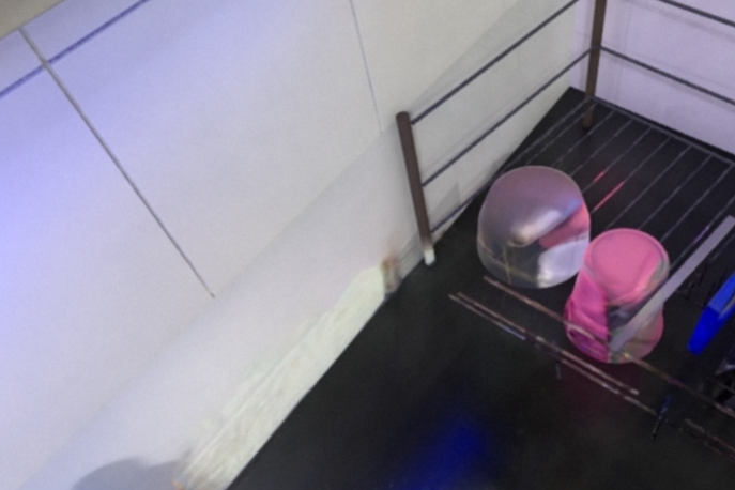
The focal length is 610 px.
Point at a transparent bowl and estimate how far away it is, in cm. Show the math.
Pixel: (517, 221)
Endpoints: (530, 288), (536, 165)
Size in the image = √((536 − 530)² + (288 − 165)²) = 123 px
True size ≈ 11.8 cm
Depth = focal length × true size / size in the image = 610 × 11.8 / 123 = 58.5 cm
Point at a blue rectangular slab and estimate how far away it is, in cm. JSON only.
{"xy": [726, 300], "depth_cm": 49.0}
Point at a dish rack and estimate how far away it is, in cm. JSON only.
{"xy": [697, 259], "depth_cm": 45.3}
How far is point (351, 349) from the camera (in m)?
0.643
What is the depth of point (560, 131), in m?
0.798
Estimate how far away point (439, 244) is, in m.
0.711
